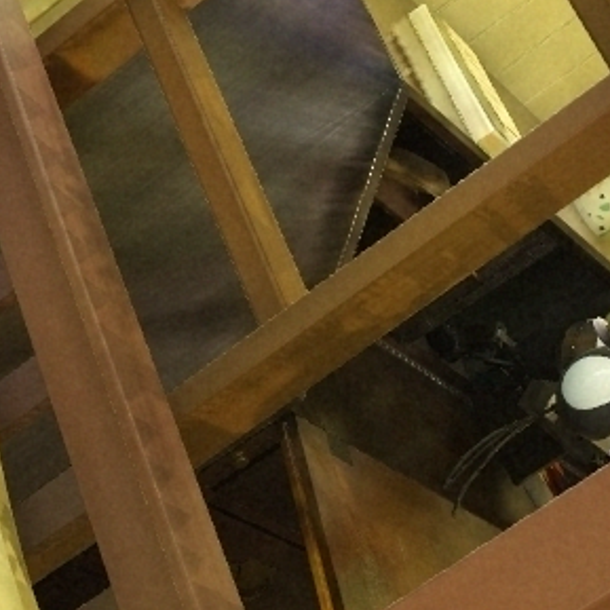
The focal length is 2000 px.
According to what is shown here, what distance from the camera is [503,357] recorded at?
2.365 metres

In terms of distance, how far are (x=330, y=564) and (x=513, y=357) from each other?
563mm

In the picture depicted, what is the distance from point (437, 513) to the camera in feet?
7.081

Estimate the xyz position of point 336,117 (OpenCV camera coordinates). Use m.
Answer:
(0.032, -0.189, 2.026)

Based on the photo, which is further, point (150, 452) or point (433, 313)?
point (433, 313)

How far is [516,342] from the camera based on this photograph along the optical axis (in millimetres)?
2354

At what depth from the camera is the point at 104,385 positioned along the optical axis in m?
1.382

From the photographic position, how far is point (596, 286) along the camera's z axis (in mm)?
2480

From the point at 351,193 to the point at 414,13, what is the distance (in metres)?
0.328

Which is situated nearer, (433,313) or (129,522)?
(129,522)

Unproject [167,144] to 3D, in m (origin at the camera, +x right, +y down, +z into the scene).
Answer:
(-0.146, -0.171, 2.136)

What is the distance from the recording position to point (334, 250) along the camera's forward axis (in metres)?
1.968

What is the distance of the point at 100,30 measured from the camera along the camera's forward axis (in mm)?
1610

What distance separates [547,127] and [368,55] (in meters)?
0.738

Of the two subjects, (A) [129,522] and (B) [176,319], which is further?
(B) [176,319]

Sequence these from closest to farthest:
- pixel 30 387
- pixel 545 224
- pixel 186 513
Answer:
pixel 186 513 < pixel 30 387 < pixel 545 224

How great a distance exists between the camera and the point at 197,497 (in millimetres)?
1332

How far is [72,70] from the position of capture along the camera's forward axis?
1.634m

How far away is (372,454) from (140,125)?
0.438 meters

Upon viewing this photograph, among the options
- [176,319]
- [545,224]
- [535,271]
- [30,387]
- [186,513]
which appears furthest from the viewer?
[535,271]

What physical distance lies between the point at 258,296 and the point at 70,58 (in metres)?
0.330

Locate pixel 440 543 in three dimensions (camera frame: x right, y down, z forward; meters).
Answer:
(0.143, 0.253, 2.124)

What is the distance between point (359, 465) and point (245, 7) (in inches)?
19.98
